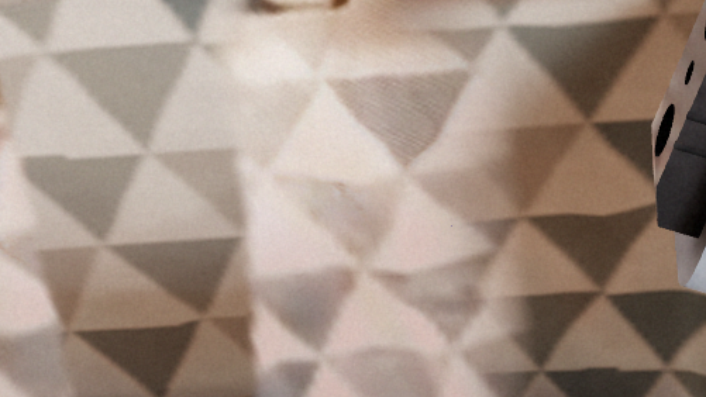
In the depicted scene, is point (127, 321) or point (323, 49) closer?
point (323, 49)

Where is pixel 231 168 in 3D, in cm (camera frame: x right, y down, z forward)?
(-4.1, -1.0, 80.1)

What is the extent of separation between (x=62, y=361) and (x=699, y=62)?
0.640 meters

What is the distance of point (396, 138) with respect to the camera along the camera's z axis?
787 millimetres

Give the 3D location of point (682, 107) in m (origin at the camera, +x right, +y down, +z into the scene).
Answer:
(0.037, -0.010, 0.267)

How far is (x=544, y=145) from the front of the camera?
0.788 m

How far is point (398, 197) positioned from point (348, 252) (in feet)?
0.119

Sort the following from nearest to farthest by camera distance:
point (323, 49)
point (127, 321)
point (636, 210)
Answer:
point (323, 49) < point (636, 210) < point (127, 321)

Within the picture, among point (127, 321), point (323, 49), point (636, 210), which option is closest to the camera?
point (323, 49)

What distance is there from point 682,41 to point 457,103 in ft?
0.251

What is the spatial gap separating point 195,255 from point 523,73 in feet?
0.482

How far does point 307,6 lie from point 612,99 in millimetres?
104

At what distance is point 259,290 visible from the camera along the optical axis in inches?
33.66

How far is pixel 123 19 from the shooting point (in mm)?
758

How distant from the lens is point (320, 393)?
2.955 feet

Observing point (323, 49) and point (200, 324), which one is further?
point (200, 324)

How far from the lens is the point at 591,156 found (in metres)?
0.792

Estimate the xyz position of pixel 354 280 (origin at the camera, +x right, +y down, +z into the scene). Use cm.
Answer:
(0.1, 2.9, 85.1)

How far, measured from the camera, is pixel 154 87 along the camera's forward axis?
2.548 feet

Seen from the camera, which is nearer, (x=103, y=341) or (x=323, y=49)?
(x=323, y=49)

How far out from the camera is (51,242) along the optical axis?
83.4 centimetres

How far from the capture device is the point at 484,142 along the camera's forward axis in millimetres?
788

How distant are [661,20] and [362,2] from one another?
0.309 ft
